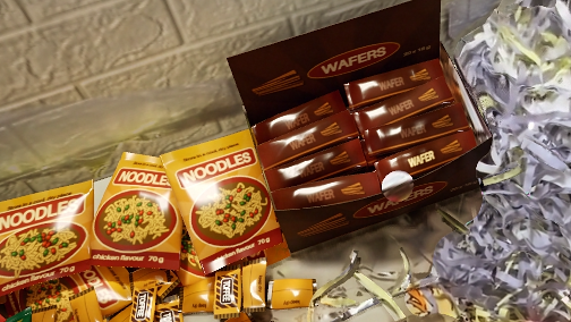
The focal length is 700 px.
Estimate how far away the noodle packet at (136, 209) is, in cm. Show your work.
True size ≈ 11.4 cm
Opposite edges: (133, 267), (139, 154)
Size in pixels = √((139 - 133)² + (267 - 154)²) = 113 px
Distance = focal length · true size / size in pixels = 700 · 11.4 / 113 = 70.6 cm
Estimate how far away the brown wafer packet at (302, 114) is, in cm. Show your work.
True size ≈ 9.8 cm
Opposite edges: (255, 134), (342, 99)
Size in pixels = √((342 - 255)² + (134 - 99)²) = 94 px
Distance = focal length · true size / size in pixels = 700 · 9.8 / 94 = 73.0 cm
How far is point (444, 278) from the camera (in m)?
0.69
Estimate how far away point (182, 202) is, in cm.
68.4
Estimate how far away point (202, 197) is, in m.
0.69
